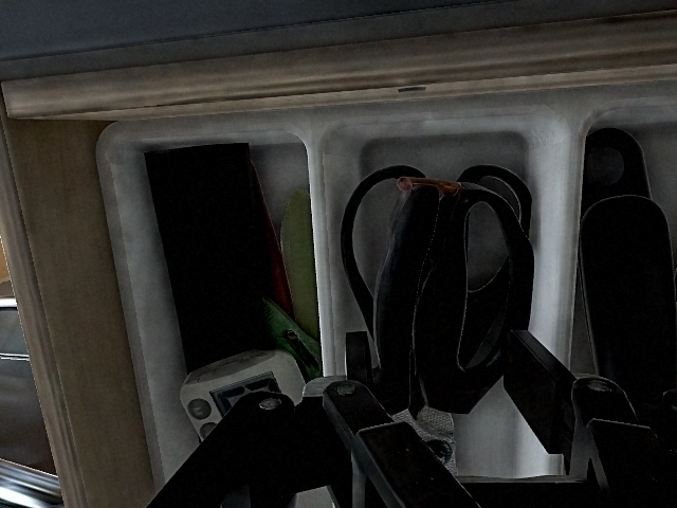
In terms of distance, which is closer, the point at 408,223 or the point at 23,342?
the point at 408,223

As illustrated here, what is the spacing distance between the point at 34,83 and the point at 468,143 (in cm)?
17.0

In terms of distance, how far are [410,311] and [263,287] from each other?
0.283 feet

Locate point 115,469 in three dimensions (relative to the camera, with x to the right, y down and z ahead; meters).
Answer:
(-0.104, 0.100, 0.221)

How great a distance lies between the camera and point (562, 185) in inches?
6.53

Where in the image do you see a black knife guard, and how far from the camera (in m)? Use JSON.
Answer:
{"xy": [191, 224], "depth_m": 0.227}

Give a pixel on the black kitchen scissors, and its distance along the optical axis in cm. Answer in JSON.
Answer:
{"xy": [443, 326], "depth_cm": 20.2}

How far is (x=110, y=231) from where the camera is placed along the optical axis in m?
0.213

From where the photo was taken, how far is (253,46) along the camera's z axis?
0.130 m

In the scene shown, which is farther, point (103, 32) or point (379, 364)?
point (379, 364)

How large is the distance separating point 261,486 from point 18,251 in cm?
13.4

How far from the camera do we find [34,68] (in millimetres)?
144

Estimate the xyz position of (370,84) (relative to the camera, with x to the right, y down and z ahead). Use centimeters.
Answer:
(0.9, -4.9, 13.6)

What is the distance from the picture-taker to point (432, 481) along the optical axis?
79 mm

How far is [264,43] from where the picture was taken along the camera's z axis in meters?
0.128

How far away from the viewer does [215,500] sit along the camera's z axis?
82 mm

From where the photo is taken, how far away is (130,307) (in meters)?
0.221

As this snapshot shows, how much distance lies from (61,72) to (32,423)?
1.441ft

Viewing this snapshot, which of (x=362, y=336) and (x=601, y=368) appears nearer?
(x=362, y=336)
